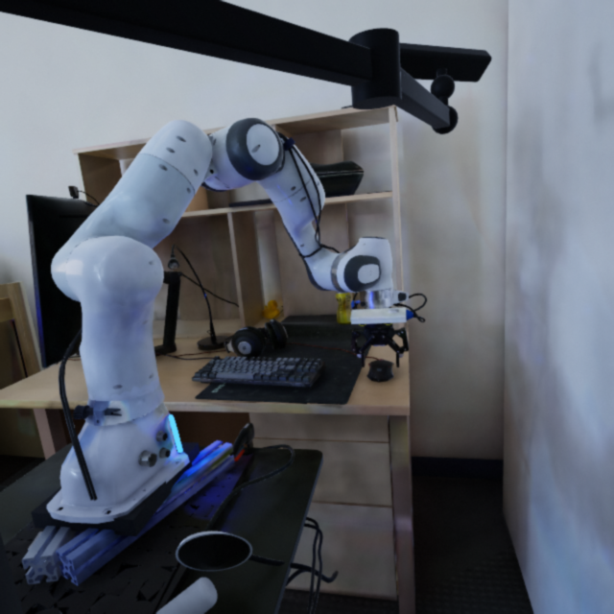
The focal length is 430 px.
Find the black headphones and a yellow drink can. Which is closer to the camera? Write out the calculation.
Black headphones: at (243, 339), depth ≈ 133.1 cm
Yellow drink can: at (342, 303), depth ≈ 158.2 cm
Depths: 133.1 < 158.2
Closer: black headphones
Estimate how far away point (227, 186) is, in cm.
81.9
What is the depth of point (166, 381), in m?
1.254
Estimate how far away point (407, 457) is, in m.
1.160
